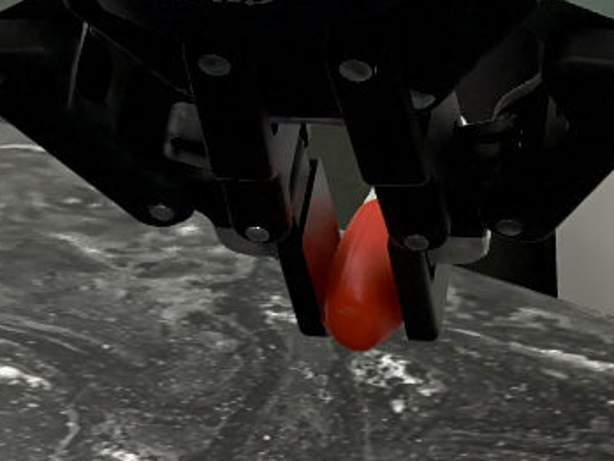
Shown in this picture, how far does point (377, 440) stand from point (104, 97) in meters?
0.269

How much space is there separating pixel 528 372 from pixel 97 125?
318 mm

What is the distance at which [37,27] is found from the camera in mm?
389

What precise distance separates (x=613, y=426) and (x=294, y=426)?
0.097 m

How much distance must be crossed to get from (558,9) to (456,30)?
0.058 ft

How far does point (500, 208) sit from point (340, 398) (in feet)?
0.962

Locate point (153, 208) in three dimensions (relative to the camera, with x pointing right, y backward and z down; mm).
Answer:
(-30, -420, -4)

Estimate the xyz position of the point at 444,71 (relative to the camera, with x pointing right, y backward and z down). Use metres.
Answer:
(0.024, -0.377, -0.027)

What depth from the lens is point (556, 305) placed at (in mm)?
751

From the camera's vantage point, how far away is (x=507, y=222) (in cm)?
40.4

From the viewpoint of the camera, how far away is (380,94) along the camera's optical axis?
37.4 cm

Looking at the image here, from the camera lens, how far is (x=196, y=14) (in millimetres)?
333

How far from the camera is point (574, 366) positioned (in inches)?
27.60

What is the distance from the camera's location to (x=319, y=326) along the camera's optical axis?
0.453m

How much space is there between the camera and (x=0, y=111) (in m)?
0.403

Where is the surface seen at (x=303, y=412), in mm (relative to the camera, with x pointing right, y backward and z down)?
(-1, -681, 57)

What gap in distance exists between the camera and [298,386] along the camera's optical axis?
0.700 metres

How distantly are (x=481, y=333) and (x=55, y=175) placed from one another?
0.262 meters
